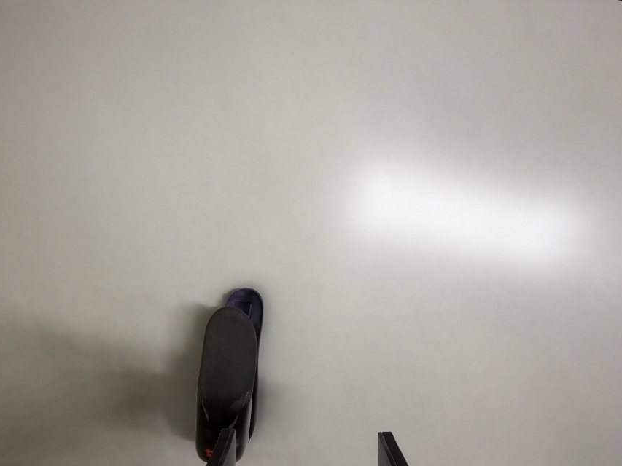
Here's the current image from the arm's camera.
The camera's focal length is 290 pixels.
Q: State whether the black stapler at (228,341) appears left or right of the gripper. Return JSON.
A: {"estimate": "left"}
Q: How far do the fingertips need to slide left or right to match up with the spot at (237,138)? Measure in centimetres. Return JSON. Count left as positive.
A: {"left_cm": 6.2}
Q: How far is the spot at (0,74) from the end effector fingertips? Measure in centimetres. Return JSON.
A: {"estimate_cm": 40.1}
Q: To get the black stapler straight ahead of the gripper, up or down in its camera view? Return JSON.
A: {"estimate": "up"}
Q: From the gripper's perspective, how far above or below its aim is the spot at (237,138)? Measure in centimetres. Return JSON. Positive means up.
A: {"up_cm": 20.6}
